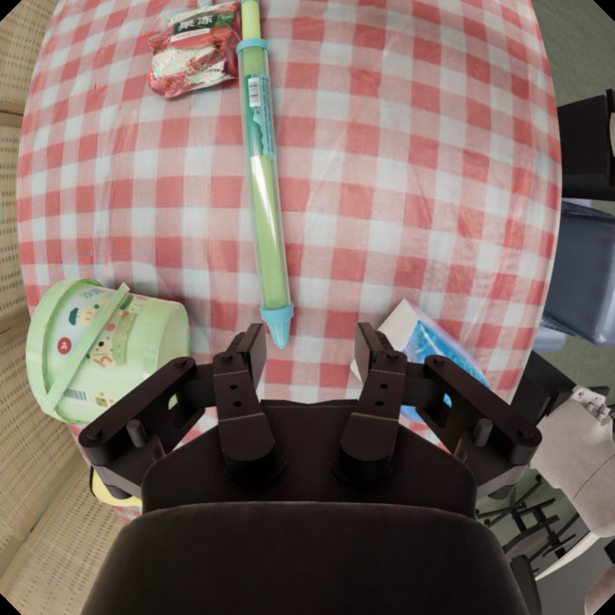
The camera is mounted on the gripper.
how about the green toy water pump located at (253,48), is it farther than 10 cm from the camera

Yes

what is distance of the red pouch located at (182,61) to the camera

17.5 cm

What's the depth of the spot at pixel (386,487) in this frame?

5.4 cm

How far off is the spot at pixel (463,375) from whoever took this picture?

9.3 cm

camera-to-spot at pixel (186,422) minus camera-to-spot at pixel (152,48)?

-7.1 cm

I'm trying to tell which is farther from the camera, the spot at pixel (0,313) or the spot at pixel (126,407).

The spot at pixel (0,313)

